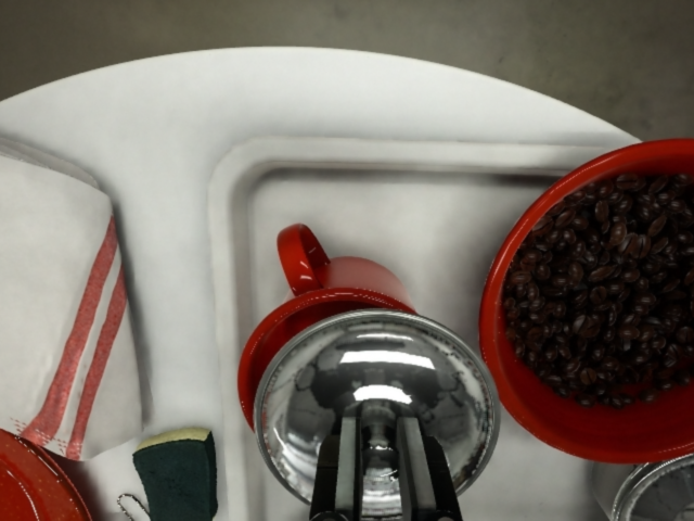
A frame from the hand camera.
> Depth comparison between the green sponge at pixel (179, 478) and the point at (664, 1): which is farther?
the point at (664, 1)
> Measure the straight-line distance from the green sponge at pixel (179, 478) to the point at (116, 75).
25.0 centimeters
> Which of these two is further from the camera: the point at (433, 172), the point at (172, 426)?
the point at (172, 426)
